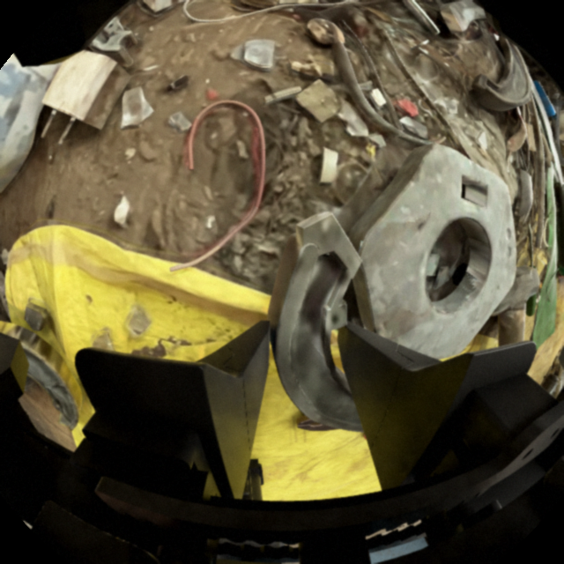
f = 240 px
Checking the pinkish red wire at (229, 101) against the dark grey curved bracket at (290, 315), the farther from the camera turns out to be the pinkish red wire.
Checking pixel (317, 410) against the flat beige flake at (316, 101), the farther from the camera turns out to be the flat beige flake at (316, 101).
Checking the grey plate at (395, 288) against pixel (211, 386), the farther from the camera turns out to be the grey plate at (395, 288).
Checking pixel (361, 345) against pixel (490, 249), the farther from the camera turns out to be pixel (490, 249).
